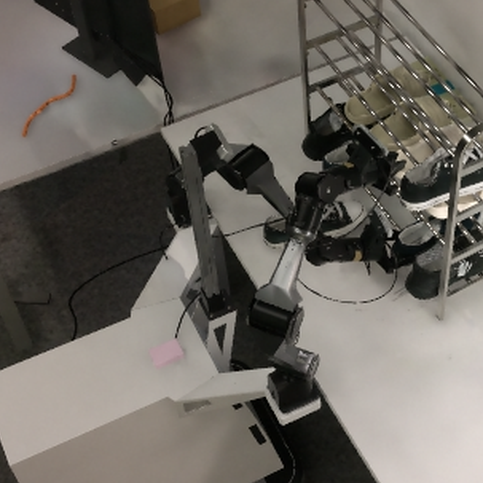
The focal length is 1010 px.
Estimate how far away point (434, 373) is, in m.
2.324
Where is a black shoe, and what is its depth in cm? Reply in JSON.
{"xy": [418, 276], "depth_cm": 232.4}
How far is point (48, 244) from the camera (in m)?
3.456
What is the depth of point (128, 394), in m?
2.363
